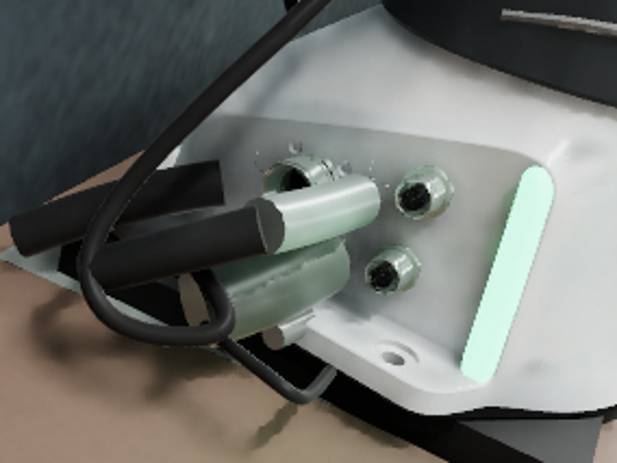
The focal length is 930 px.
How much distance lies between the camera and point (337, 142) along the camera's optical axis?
34.2 cm

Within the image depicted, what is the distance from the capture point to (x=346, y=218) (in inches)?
12.36

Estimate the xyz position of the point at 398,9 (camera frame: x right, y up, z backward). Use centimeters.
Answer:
(2.8, 7.5, -34.4)

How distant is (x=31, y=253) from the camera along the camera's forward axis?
1.170ft

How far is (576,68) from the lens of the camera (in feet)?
1.017

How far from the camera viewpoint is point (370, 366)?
33.0 cm

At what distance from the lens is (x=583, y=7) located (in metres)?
0.305

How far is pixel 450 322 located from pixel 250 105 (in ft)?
0.352

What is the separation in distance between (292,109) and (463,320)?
9.6cm

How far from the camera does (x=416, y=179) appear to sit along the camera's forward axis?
0.321 meters

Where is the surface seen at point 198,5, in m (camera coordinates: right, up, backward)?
(-0.074, 0.147, -0.627)

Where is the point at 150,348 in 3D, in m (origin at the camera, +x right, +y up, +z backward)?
(-0.058, -0.044, -0.343)

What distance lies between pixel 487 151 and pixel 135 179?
0.112m

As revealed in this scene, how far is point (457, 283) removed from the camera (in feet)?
1.099

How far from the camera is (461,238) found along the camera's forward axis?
1.083ft
